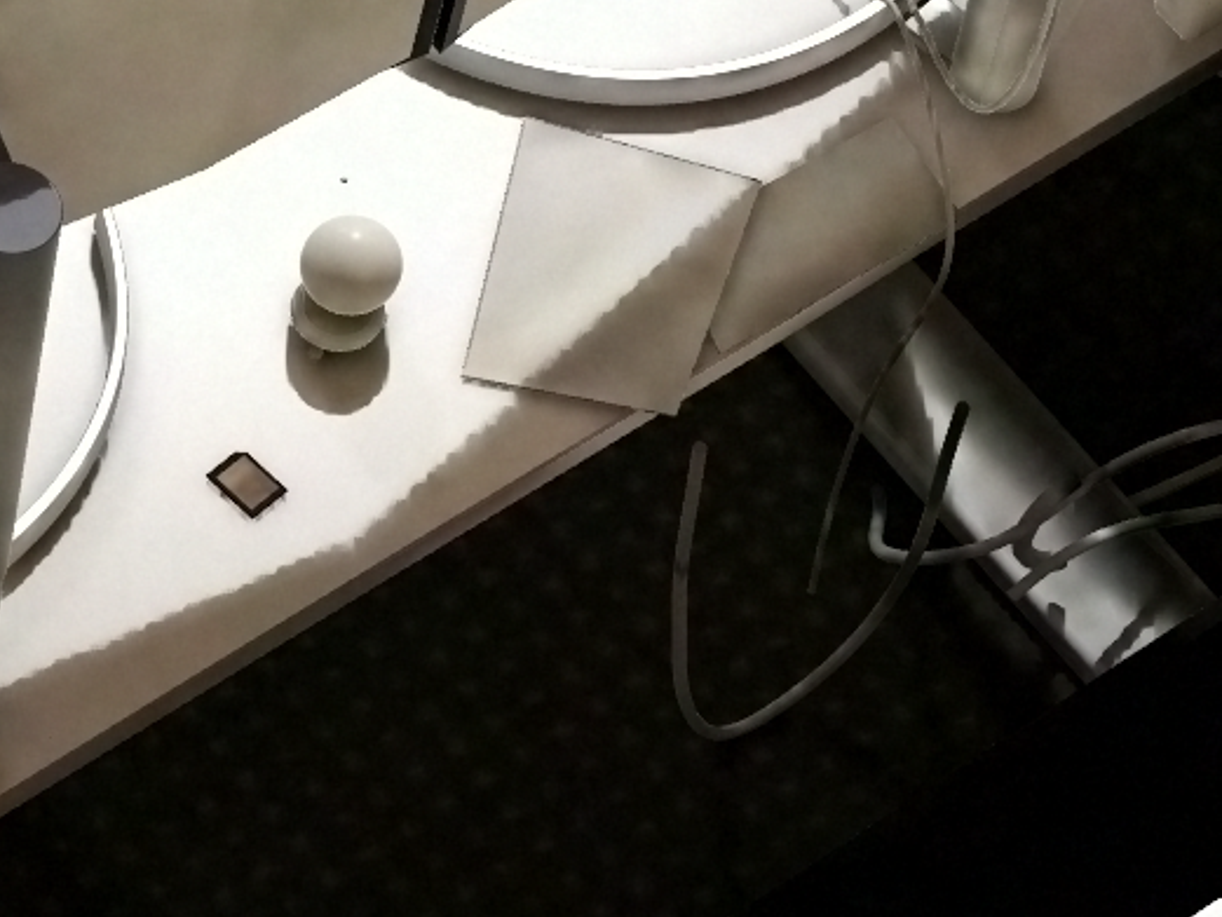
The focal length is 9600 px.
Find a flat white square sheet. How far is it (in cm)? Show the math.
Position in the image: (627, 268)
Edge pixels: (492, 246), (717, 302)
Apparent size = √((717 - 492)² + (302 - 246)²) = 232 px
Physical size ≈ 11.2 cm
Distance from the camera = focal length × physical size / apparent size = 9600 × 11.2 / 232 = 463.4 cm
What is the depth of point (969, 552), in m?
5.336
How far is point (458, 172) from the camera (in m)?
4.660
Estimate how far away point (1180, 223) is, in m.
5.639
